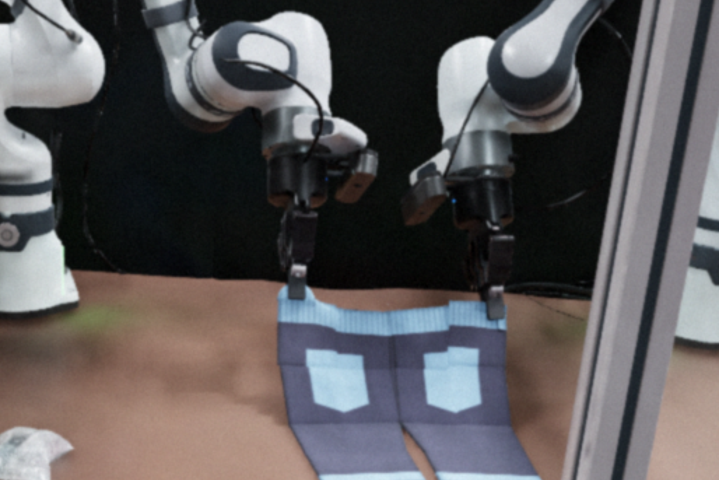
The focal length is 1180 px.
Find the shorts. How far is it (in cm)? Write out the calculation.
Pixel: (399, 379)
Opposite edges: (282, 386), (507, 386)
Size in the image = 507 - 282 = 225 px
Actual size ≈ 28.2 cm
Distance from the camera = focal length · actual size / size in the image = 1180 · 28.2 / 225 = 147.9 cm
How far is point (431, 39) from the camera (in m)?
1.84
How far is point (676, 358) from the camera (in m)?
1.73
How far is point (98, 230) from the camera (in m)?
1.92
